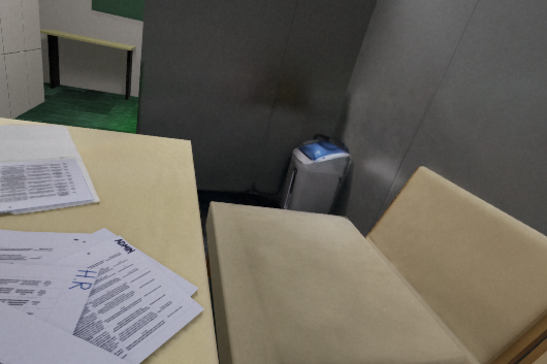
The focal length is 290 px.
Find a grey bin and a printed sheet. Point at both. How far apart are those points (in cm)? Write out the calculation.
Grey bin: at (320, 170), depth ≈ 190.9 cm
Printed sheet: at (23, 242), depth ≈ 45.5 cm
Offset in the image plane ≈ 86.6 cm
Depth offset = 190.9 - 45.5 = 145.4 cm
Straight-line distance = √(offset in the image plane² + depth offset²) = √(86.6² + 145.4²) = 169.2 cm
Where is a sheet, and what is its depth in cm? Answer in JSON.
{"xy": [27, 189], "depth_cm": 58.2}
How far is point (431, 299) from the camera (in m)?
1.142
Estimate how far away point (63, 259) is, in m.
0.439
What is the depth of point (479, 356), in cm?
95.2
